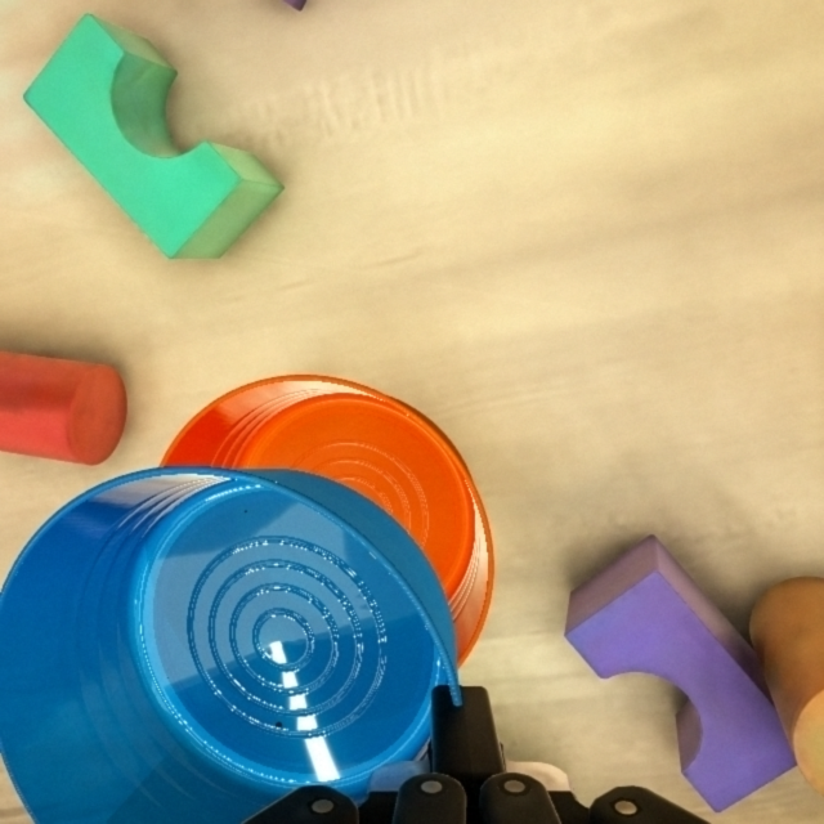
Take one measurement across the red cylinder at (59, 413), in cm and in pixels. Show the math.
Real size ≈ 3.7 cm
Opposite edges: (53, 459), (66, 360)
Size in pixels = √((66 - 53)² + (459 - 360)²) = 100 px
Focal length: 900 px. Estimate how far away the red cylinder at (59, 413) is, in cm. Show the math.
Depth = focal length × real size / size in pixels = 900 × 3.7 / 100 = 33.3 cm
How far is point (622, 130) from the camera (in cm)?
29.6
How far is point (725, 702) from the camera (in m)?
0.283
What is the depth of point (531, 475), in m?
0.324
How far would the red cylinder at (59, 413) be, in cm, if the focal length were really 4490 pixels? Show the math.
Depth = focal length × real size / size in pixels = 4490 × 3.7 / 100 = 166.1 cm
